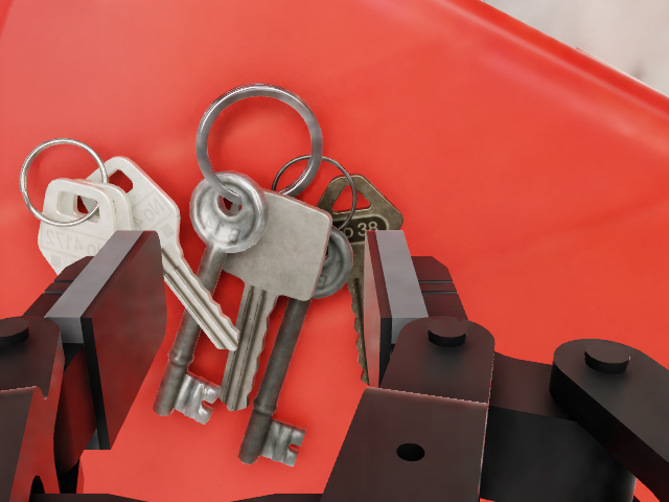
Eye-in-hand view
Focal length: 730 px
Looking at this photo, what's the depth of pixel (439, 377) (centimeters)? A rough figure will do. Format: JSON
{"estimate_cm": 8}

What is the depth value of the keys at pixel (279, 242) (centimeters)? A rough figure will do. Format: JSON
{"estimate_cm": 16}

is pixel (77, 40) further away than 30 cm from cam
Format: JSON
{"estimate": false}

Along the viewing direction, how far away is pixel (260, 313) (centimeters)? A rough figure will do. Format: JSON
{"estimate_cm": 17}

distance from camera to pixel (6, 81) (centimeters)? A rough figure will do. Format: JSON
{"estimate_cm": 16}

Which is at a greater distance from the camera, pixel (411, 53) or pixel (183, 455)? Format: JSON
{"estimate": "pixel (183, 455)"}

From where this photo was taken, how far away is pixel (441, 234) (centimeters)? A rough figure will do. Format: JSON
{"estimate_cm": 17}

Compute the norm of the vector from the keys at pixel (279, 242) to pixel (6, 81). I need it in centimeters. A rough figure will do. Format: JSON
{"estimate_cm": 7}

